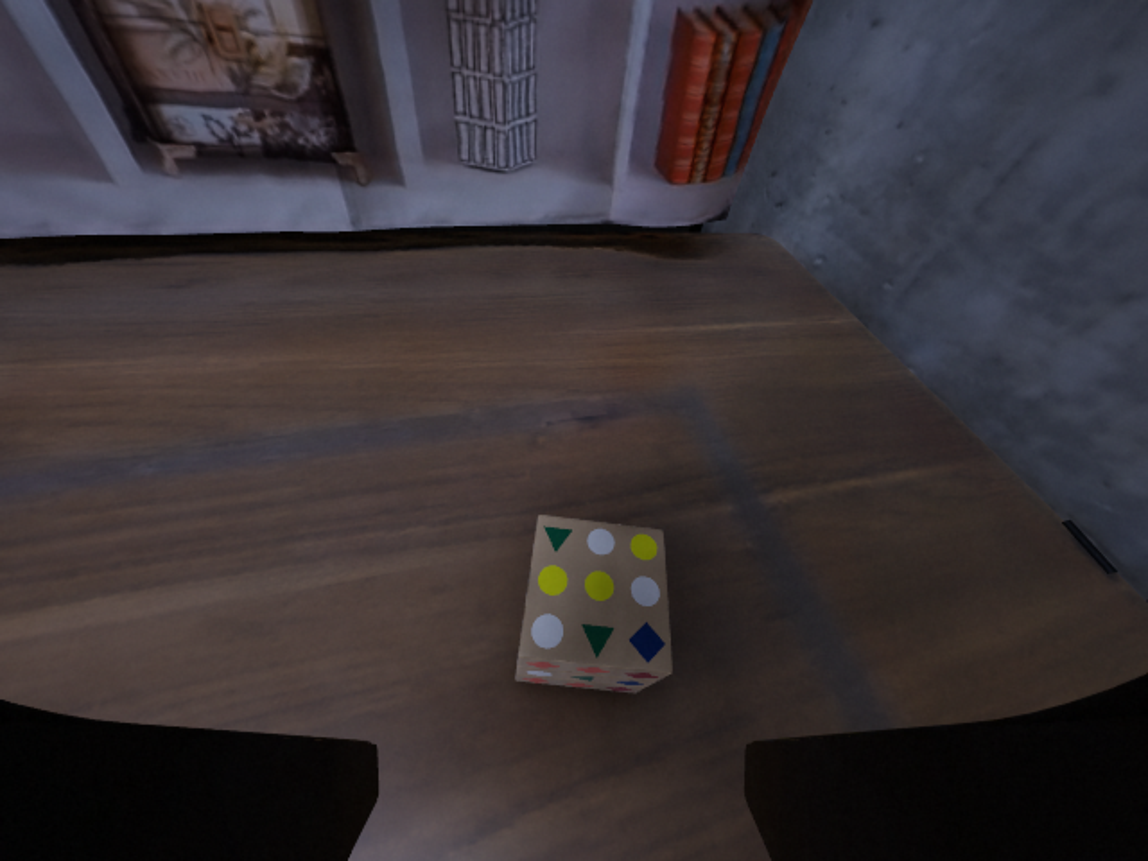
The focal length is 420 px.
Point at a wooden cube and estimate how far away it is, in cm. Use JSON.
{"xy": [596, 621], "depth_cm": 15.8}
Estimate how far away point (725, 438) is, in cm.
30.0
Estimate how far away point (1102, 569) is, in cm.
27.1
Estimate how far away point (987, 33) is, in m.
0.310
